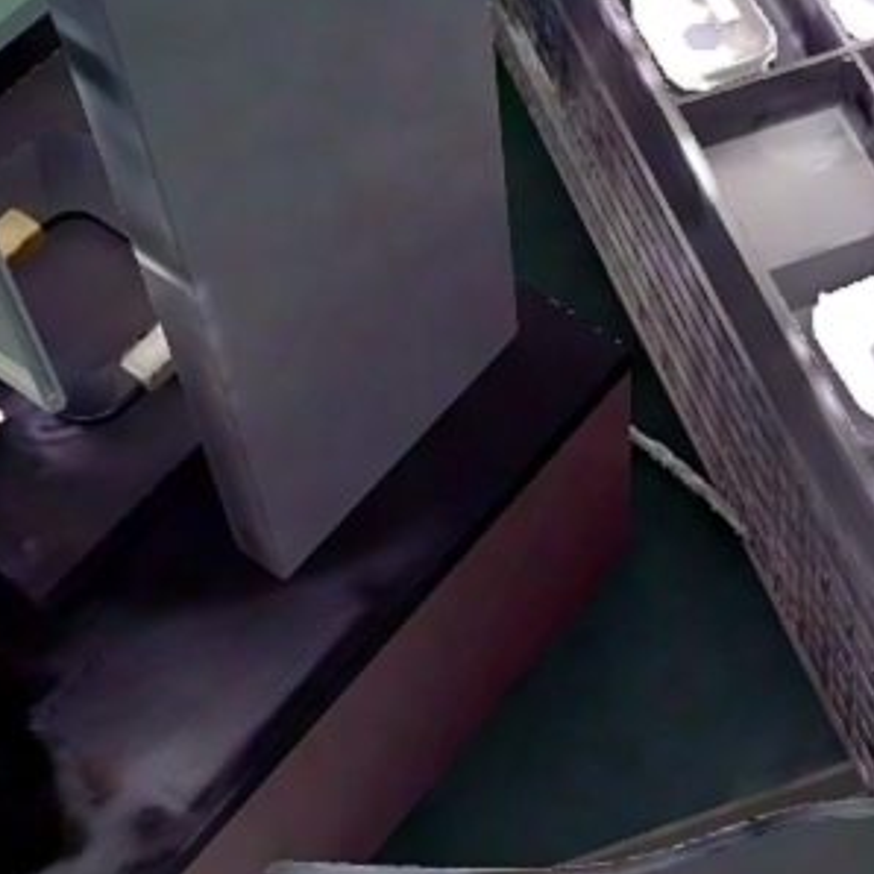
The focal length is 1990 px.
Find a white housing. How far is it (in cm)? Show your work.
Position in the image: (711, 42)
Endpoints: (648, 44), (759, 9)
Span in the image = √((759 - 648)² + (44 - 9)²) = 116 px
True span ≈ 4.0 cm
Depth = focal length · true span / span in the image = 1990 · 4.0 / 116 = 68.6 cm
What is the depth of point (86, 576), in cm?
51.7
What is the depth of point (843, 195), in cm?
62.6
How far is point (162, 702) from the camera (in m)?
0.50
